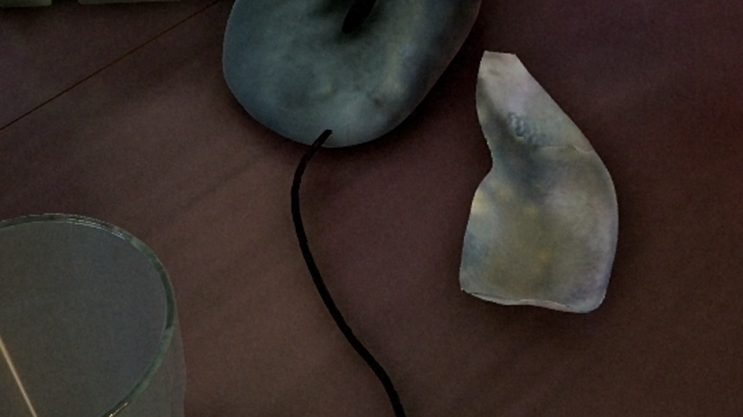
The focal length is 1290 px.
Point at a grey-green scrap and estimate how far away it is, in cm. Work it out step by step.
Position in the image: (548, 182)
Edges: (485, 177), (614, 189)
Apparent span = √((614 - 485)² + (189 - 177)²) = 130 px
Actual span ≈ 3.3 cm
Depth = focal length × actual span / apparent span = 1290 × 3.3 / 130 = 32.7 cm
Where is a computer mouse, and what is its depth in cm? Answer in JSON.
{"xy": [371, 55], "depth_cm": 32.5}
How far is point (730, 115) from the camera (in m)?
0.339
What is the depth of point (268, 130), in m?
0.338
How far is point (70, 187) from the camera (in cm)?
32.6
